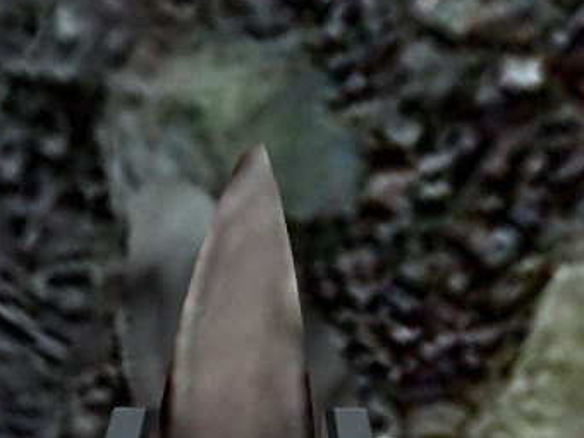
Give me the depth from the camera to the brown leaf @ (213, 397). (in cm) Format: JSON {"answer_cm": 16.5}
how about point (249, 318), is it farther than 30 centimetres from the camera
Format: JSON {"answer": false}
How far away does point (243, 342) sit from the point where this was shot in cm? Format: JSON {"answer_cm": 16.4}
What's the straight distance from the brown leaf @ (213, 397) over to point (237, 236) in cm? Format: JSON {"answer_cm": 2.7}
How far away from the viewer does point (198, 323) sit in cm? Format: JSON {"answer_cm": 16.0}
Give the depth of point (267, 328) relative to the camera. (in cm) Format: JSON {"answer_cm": 16.4}
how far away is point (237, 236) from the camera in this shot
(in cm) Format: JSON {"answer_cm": 15.7}
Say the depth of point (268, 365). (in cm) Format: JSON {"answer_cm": 16.7}
